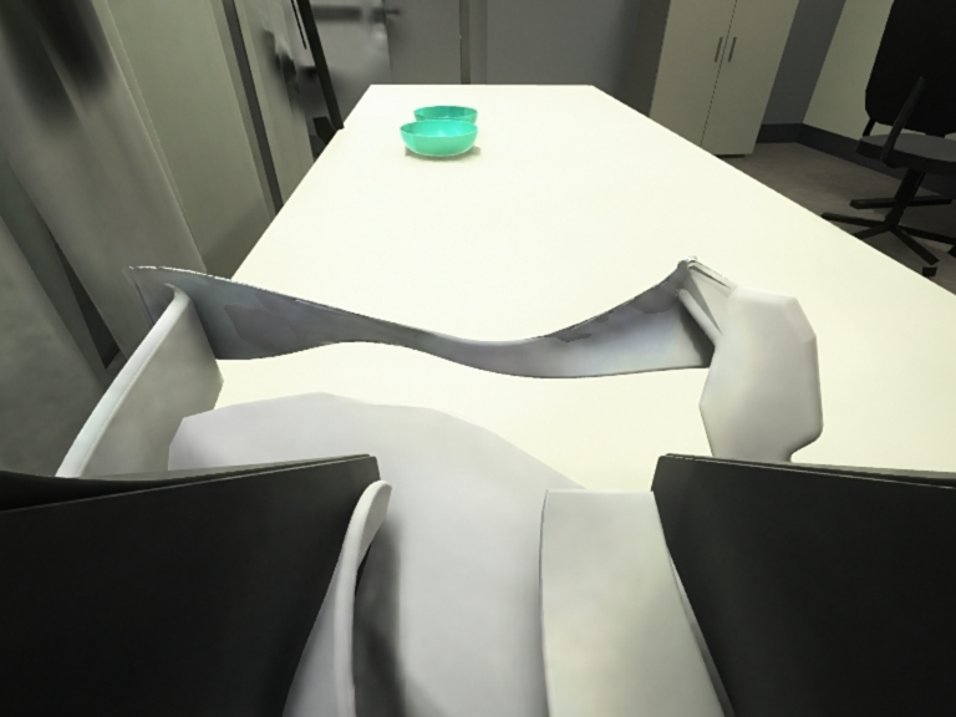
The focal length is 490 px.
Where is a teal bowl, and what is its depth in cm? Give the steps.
Position in the image: (452, 133)
Endpoints: (402, 137), (476, 137)
Apparent span = 476 - 402 = 74 px
True span: about 13.8 cm
Depth = focal length * true span / apparent span = 490 * 13.8 / 74 = 91.4 cm
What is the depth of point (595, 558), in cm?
8.1
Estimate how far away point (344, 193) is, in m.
0.751
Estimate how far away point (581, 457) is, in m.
0.327
